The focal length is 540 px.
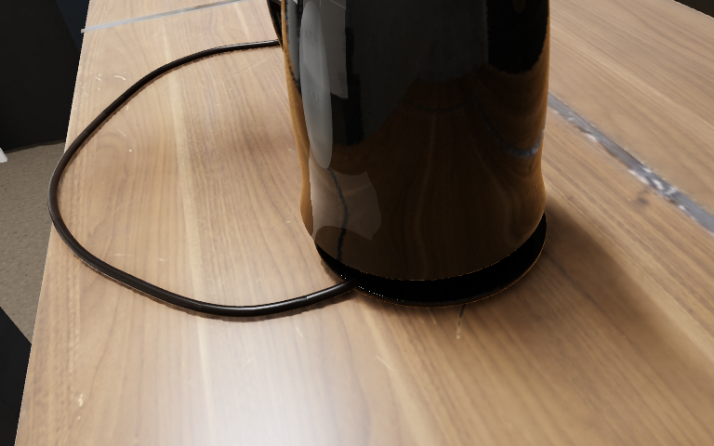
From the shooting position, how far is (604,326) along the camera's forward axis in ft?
1.086

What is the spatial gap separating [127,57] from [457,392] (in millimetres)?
611

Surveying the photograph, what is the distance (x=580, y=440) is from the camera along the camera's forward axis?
11.05 inches

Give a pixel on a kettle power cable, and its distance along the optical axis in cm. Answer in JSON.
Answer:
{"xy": [233, 309], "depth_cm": 35.7}

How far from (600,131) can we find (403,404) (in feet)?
1.052

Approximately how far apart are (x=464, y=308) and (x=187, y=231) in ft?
0.741

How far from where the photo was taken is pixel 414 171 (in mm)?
283

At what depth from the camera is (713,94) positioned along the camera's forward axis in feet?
1.680

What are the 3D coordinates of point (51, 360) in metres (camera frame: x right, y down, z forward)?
(-0.197, 0.089, 0.349)

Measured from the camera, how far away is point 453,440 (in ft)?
0.940

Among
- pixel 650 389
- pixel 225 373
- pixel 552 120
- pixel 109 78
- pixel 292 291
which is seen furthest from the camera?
pixel 109 78

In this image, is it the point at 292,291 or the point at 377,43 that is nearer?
the point at 377,43

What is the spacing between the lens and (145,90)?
0.622 metres

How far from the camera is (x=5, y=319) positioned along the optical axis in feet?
2.654

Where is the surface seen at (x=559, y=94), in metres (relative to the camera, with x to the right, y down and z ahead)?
(0.201, -0.128, 0.537)

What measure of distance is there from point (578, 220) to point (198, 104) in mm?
405

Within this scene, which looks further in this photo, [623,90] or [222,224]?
[623,90]

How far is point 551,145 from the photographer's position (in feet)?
1.556
